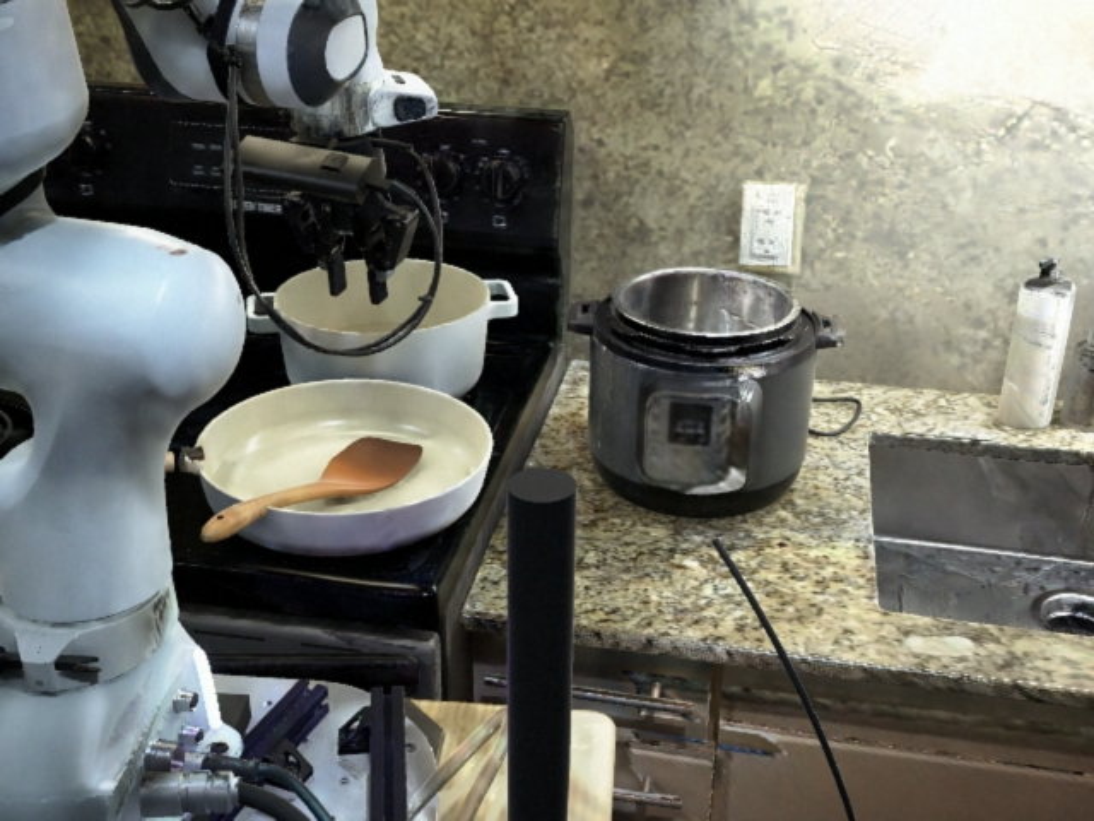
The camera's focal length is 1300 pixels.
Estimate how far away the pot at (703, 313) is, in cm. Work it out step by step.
Physical size: about 19.7 cm
Edge pixels: (615, 307), (801, 307)
Size in the image = 801 - 615 = 186 px
Depth = focal length * physical size / size in the image = 1300 * 19.7 / 186 = 137.7 cm
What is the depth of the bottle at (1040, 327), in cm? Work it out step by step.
Physical size: about 21.4 cm
Edge pixels: (1022, 429), (1054, 254)
Size in the image = sqrt((1054 - 1022)^2 + (429 - 254)^2) = 178 px
Depth = focal length * physical size / size in the image = 1300 * 21.4 / 178 = 156.3 cm
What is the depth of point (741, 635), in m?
1.206
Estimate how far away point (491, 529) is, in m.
1.377
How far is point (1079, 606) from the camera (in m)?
1.558
